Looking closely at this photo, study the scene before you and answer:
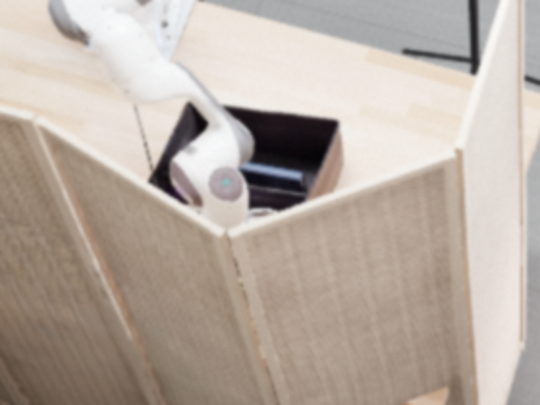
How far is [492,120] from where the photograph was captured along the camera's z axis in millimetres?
3772

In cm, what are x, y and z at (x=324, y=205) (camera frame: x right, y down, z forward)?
(8.8, 0.5, 344.9)

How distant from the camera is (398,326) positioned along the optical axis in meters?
4.012

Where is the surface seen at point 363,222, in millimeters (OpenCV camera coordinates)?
(155, 34, 3569)

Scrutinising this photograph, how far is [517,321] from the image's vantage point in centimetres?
497.6

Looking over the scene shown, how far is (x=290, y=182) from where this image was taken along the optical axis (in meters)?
4.452

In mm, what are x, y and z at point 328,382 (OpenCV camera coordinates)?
(113, 347, 4135)

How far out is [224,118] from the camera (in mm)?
4253

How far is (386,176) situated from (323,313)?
0.466 m

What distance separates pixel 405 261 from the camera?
3.765m

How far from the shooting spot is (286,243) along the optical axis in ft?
11.609

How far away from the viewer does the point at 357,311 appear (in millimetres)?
3885

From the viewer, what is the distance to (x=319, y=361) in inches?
158.56

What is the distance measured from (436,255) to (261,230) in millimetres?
461
